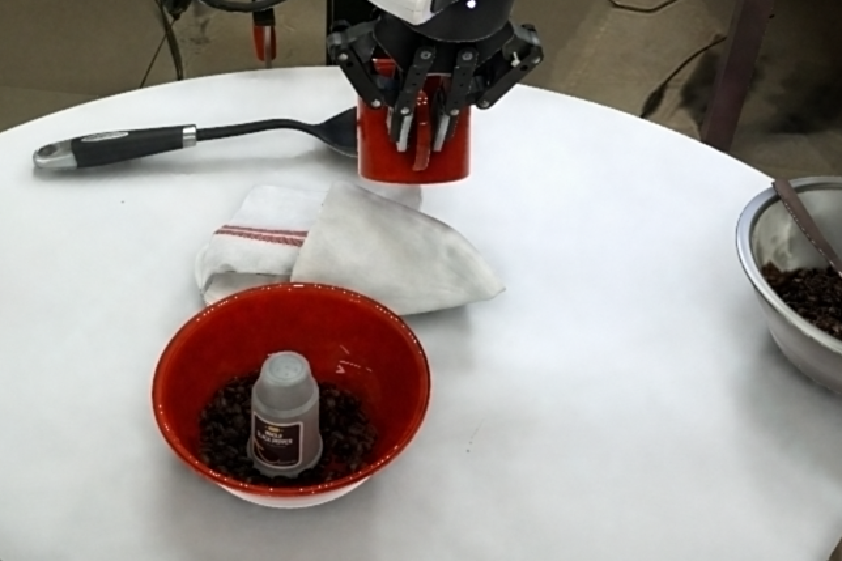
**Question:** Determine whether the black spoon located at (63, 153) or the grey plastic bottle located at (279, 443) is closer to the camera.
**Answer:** The grey plastic bottle

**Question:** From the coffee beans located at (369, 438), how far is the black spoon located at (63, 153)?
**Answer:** 36.7 cm

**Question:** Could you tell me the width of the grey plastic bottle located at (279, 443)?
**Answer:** 3.9 cm

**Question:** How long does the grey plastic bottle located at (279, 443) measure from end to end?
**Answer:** 7.5 cm

